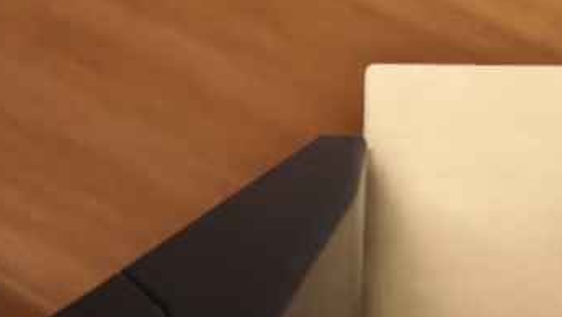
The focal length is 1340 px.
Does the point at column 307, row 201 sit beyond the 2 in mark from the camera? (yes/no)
Yes.
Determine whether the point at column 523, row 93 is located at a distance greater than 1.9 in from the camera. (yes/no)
Yes.
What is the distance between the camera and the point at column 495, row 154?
4.2 in.
